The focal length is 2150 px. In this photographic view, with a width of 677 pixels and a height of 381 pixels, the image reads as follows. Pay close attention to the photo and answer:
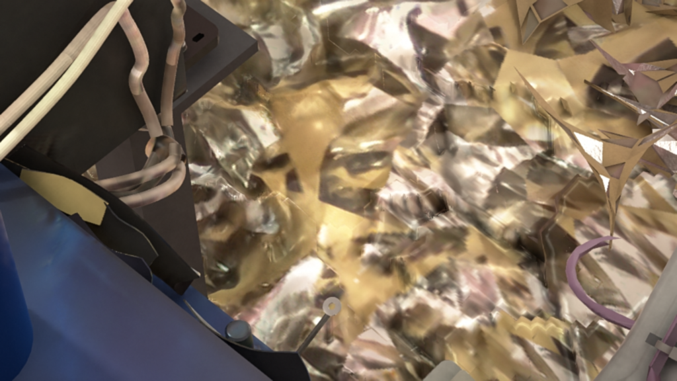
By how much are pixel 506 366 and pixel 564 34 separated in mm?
490

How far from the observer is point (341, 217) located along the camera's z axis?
2132 millimetres

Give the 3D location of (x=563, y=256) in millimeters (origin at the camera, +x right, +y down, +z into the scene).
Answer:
(226, 66, 2161)

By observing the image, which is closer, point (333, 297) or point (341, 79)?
point (333, 297)

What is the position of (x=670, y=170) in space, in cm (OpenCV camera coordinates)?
(34.3, -2.0, 222.3)

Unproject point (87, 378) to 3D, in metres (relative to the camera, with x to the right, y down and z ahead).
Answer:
(-0.100, 0.075, 0.859)

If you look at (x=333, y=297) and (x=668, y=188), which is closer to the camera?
(x=333, y=297)

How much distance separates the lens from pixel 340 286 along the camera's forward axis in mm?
2090

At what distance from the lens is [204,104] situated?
2182 mm

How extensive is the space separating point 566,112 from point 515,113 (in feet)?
0.208

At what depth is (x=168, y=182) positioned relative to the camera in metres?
1.001

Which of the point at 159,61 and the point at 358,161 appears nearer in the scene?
the point at 159,61

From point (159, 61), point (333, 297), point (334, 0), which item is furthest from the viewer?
point (334, 0)

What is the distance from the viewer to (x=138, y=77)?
3.260 feet

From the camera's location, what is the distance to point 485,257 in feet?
7.133

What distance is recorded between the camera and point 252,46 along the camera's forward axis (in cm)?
164.8

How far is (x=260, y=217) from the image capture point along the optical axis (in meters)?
2.119

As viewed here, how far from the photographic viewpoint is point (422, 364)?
6.929 ft

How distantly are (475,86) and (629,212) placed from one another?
0.678 feet

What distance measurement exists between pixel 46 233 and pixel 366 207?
49.36 inches

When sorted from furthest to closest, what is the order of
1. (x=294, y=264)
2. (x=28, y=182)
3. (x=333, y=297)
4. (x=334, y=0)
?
(x=334, y=0) → (x=294, y=264) → (x=333, y=297) → (x=28, y=182)

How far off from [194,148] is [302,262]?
0.591ft

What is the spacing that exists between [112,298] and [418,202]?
4.253 ft
